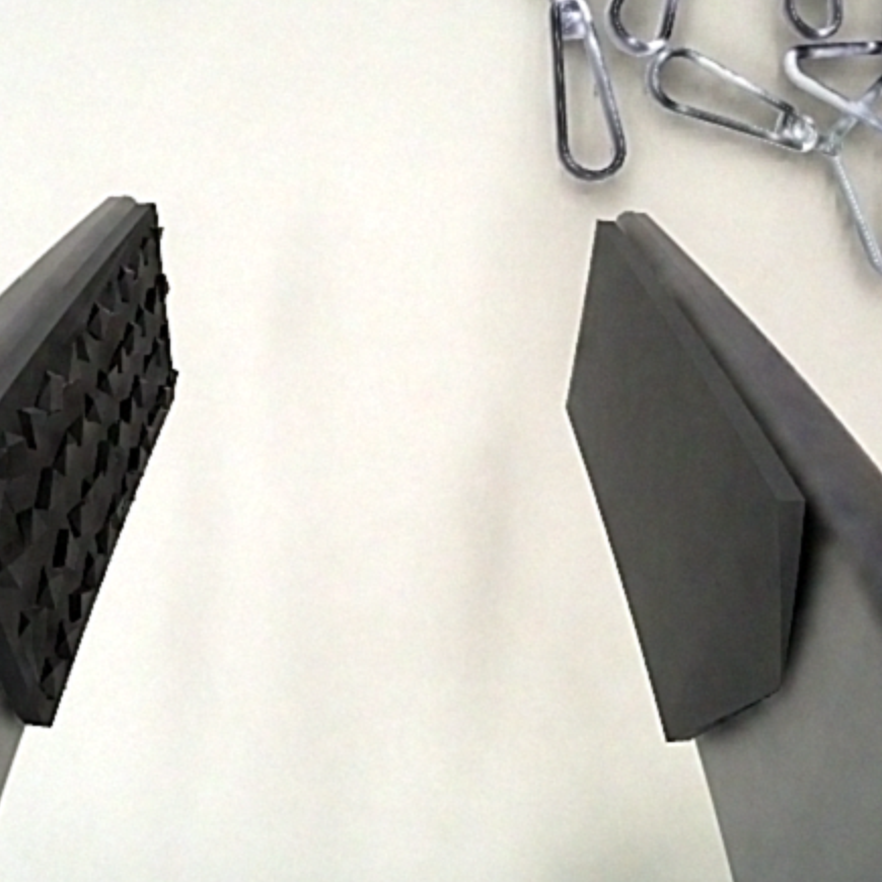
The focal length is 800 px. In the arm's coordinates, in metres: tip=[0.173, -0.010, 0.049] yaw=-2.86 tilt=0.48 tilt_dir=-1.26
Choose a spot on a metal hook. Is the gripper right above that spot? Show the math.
Metal hook: at (574, 11)
Where the gripper would land: (377, 319)
Offset right in the image ≈ 0.034 m
Offset up in the image ≈ 0.061 m
Image right, in the arm's axes = (cos(yaw), sin(yaw)) = (cos(-2.86), sin(-2.86)) = (-0.961, -0.278)
Image up, in the arm's axes = (-sin(yaw), cos(yaw)) = (0.278, -0.961)
Move = offset right × image right + offset up × image up = 0.034 × (-0.961, -0.278) + 0.061 × (0.278, -0.961) = (-0.016, -0.068) m
Target = tip + move = (0.173, -0.010) + (-0.016, -0.068) = (0.157, -0.078) m
Length of the move = √((-0.016)² + (-0.068)²) = 0.070 m
Lined up (within 0.02 m)? 0.070 ≥ 0.02, so no
